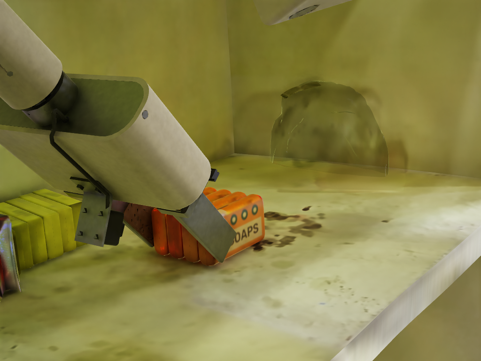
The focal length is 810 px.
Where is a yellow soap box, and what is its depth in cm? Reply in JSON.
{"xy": [43, 212], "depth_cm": 66.0}
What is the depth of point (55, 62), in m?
0.494
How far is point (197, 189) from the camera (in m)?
0.527
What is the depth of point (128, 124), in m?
0.473
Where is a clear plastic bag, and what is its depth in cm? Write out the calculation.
Location: (307, 141)
Endpoints: (328, 172), (335, 83)
Size in pixels = sqrt((335 - 328)**2 + (172 - 83)**2) = 89 px
True size ~ 9.5 cm
Depth = focal length * true size / size in pixels = 810 * 9.5 / 89 = 86.5 cm
